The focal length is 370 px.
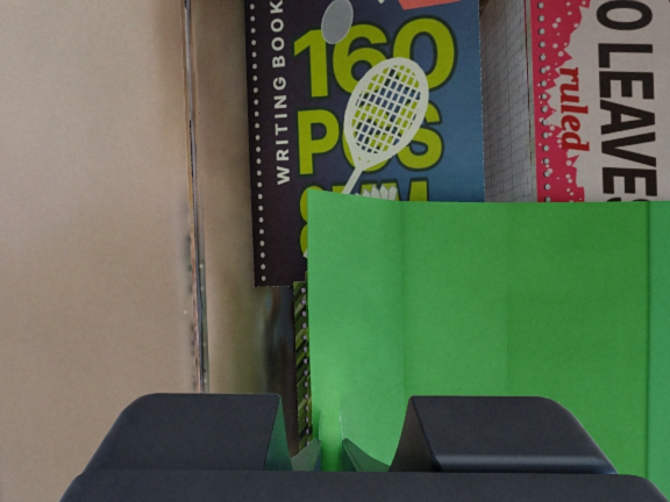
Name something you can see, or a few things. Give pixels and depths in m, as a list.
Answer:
- green notebook (303, 437): 0.236 m

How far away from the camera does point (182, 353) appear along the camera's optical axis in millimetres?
164

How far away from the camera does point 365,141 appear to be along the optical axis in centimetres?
23.2

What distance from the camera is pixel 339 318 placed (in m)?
0.172

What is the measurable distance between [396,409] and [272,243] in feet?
0.398

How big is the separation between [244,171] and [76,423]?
0.168m

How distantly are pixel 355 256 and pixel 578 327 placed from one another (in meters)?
0.142

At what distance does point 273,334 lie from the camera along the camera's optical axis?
0.292 meters

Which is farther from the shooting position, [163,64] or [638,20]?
[638,20]

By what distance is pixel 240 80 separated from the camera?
22.1 cm

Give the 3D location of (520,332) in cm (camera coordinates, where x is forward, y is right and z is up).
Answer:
(22.0, 10.7, -4.8)

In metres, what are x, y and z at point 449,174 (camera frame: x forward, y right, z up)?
(0.230, 0.069, 0.047)

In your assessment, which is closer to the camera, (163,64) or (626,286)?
(163,64)

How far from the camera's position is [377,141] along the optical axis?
231 millimetres

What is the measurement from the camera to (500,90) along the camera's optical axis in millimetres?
267

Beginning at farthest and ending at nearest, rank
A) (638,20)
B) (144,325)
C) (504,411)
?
(638,20) > (144,325) > (504,411)

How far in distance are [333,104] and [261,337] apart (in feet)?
0.531

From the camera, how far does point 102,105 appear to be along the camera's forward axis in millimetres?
174
